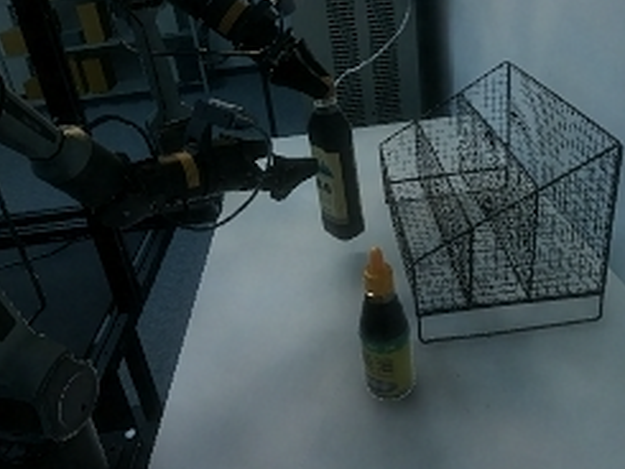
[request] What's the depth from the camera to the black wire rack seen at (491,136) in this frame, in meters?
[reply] Around 0.714m
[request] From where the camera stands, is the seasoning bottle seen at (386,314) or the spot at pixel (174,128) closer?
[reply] The seasoning bottle seen at (386,314)
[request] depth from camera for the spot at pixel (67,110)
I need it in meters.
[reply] Around 0.672m
